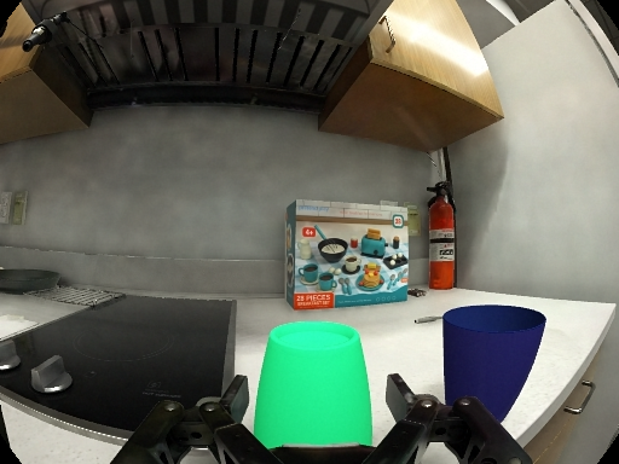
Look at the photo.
I need to know which is nearer the camera, the blue cup seen at (493, 359) or the spot at (351, 181). Answer in a sentence. -> I'd say the blue cup seen at (493, 359).
I need to know which is nearer the camera, the toy kitchen set box seen at (347, 271) or the spot at (248, 294). Answer in a sentence. -> I'd say the toy kitchen set box seen at (347, 271).
I need to know which is nearer the camera, the fire extinguisher seen at (438, 231) or the stove knob seen at (56, 366). Answer in a sentence. -> I'd say the stove knob.
I need to know which is nearer the camera, the spot at (512, 189) or the spot at (242, 64). Answer in a sentence. -> I'd say the spot at (242, 64).
